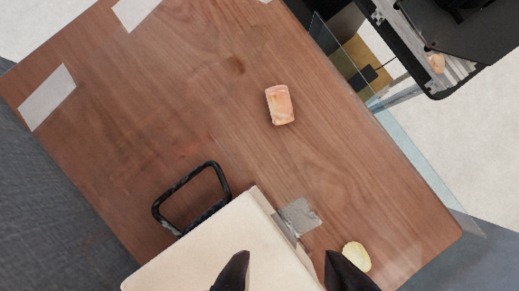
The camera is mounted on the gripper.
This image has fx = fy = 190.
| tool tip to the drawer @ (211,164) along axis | 97 mm |
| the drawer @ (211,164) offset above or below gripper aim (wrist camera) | 67 mm up |
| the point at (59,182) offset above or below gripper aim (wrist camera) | 41 mm up |
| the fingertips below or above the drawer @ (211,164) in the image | below |
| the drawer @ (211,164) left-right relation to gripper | left |
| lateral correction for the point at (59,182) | left |
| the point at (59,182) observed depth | 264 mm |
